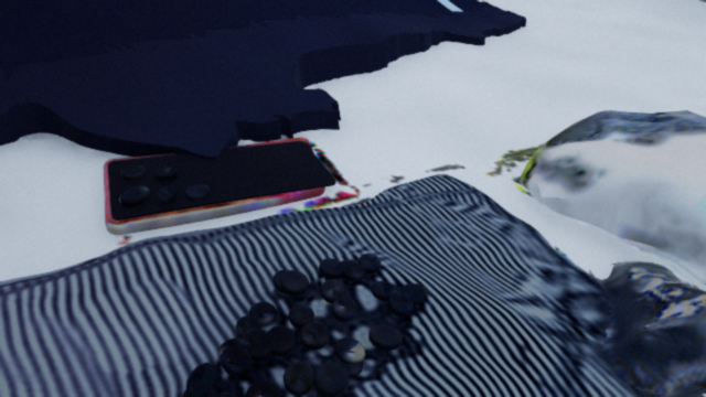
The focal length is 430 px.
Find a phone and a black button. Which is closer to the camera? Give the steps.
Phone: at (266, 171), depth ≈ 32.3 cm
Black button: at (376, 290), depth ≈ 23.4 cm
Comparison: 23.4 < 32.3
Closer: black button
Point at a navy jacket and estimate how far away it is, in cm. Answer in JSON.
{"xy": [263, 83], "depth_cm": 40.6}
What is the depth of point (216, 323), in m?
0.217
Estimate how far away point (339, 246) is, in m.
0.276
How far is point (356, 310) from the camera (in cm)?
23.0
